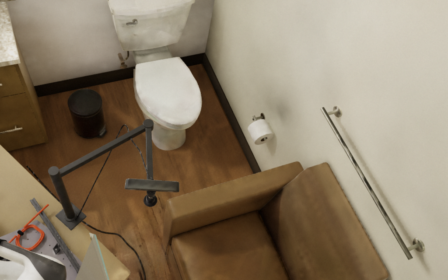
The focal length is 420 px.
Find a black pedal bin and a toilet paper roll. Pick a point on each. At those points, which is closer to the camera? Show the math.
Black pedal bin: pixel (94, 124), depth ≈ 266.2 cm
Toilet paper roll: pixel (258, 133), depth ≈ 236.4 cm
Depths: 236.4 < 266.2
Answer: toilet paper roll
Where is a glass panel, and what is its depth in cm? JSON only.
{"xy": [90, 266], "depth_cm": 59.8}
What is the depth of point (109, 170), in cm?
269.5
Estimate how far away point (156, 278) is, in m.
2.409
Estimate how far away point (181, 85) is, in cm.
256.5
